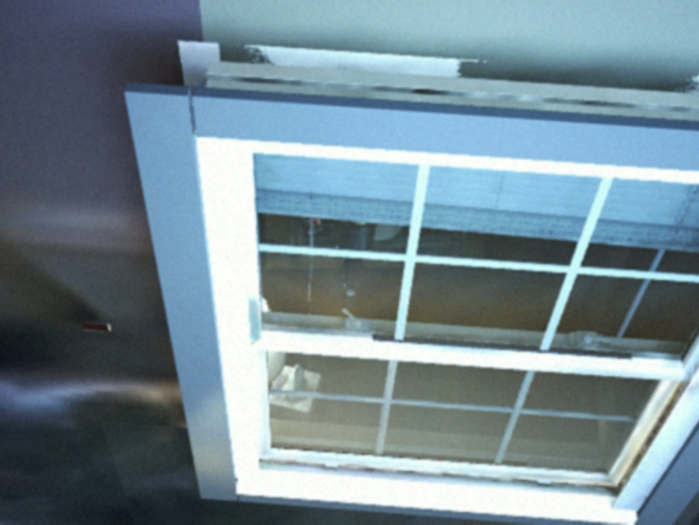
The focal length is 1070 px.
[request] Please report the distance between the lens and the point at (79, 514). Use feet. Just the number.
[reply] 9.9
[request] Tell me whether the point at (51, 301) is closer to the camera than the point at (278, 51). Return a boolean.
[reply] false
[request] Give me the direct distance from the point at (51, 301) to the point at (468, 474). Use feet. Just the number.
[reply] 3.3
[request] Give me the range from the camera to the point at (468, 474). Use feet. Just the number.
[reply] 8.1
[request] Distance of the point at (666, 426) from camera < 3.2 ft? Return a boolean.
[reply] false
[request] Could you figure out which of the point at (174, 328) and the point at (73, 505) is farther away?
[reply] point at (73, 505)
